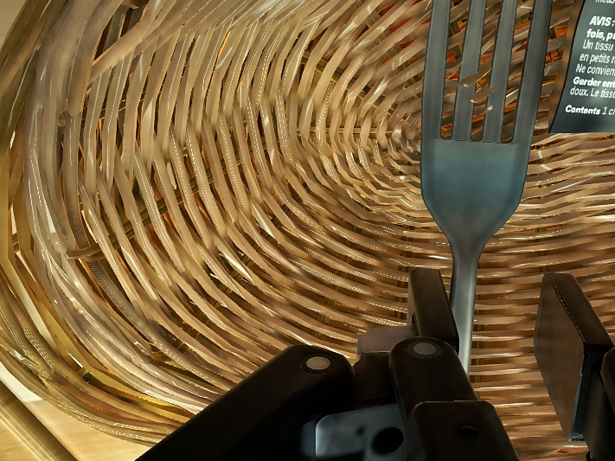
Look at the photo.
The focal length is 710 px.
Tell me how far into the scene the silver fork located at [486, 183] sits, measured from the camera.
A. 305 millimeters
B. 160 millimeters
B
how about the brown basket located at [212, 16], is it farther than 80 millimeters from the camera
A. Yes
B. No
A
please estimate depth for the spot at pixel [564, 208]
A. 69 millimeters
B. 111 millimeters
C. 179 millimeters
C
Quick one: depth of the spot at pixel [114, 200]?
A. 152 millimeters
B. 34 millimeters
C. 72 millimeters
A
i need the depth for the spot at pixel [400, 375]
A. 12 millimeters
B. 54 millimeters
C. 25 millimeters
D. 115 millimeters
D
